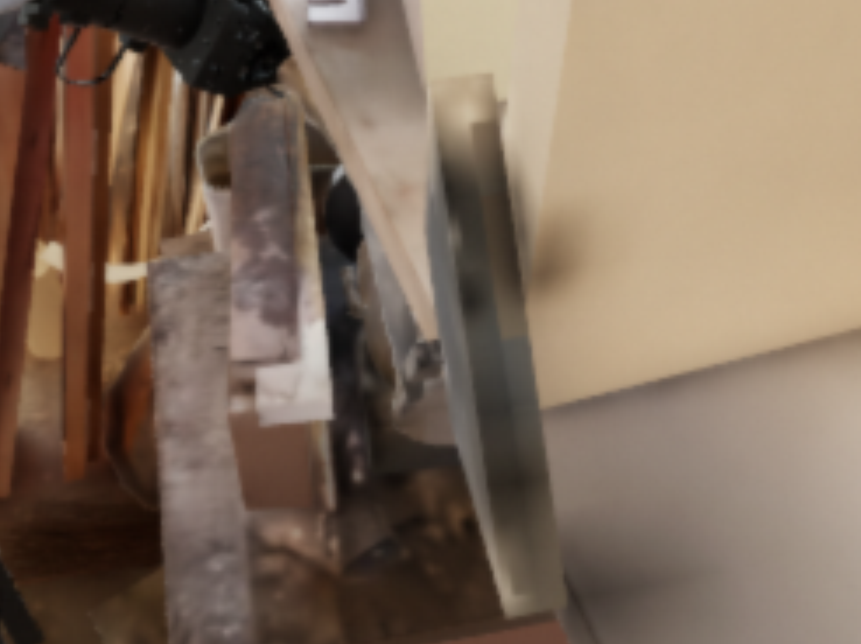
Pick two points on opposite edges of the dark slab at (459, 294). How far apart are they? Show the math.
Real size ≈ 16.6 cm
Endpoints: (429, 80), (505, 615)
Size in the image = √((505 − 429)² + (615 − 80)²) = 540 px
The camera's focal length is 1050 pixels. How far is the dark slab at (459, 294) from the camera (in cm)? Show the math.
Depth = focal length × real size / size in the image = 1050 × 16.6 / 540 = 32.3 cm
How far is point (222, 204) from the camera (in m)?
1.008
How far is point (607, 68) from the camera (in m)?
0.263
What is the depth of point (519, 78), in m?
0.295
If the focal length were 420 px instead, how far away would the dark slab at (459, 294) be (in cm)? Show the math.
Depth = focal length × real size / size in the image = 420 × 16.6 / 540 = 12.9 cm
